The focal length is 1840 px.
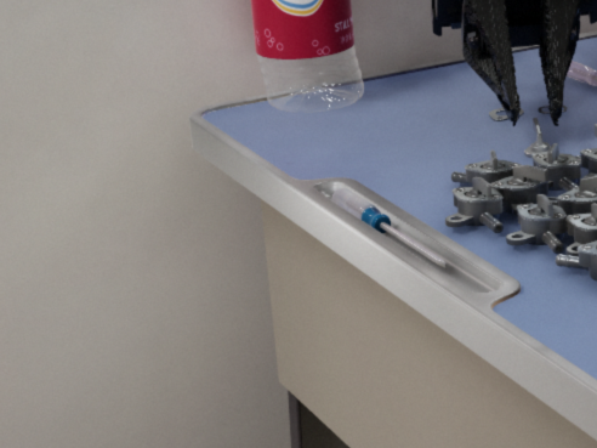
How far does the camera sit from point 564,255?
0.869 metres

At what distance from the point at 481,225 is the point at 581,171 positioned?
0.100 meters

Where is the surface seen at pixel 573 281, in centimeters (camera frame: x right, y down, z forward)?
(12.8, 2.7, 85.8)

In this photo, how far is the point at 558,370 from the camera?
2.498ft

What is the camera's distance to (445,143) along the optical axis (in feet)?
3.556

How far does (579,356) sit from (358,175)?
11.44 inches

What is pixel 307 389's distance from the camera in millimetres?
1163

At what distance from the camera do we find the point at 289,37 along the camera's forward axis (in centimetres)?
115.5

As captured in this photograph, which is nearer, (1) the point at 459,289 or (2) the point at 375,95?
(1) the point at 459,289

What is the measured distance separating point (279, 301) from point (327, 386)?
0.254 ft

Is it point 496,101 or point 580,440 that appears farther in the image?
point 496,101

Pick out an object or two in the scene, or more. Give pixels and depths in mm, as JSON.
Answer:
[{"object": "screwdriver", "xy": [350, 205], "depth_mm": 974}, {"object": "clear water bottle", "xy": [284, 33], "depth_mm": 1155}]

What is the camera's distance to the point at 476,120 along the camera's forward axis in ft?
3.687

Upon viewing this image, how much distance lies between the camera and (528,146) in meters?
1.065

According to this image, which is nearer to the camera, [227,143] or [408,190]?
[408,190]

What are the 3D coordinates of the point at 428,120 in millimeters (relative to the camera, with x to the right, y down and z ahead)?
(80, -63, 1133)

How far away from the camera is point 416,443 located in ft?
3.311

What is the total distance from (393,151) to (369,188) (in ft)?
0.250
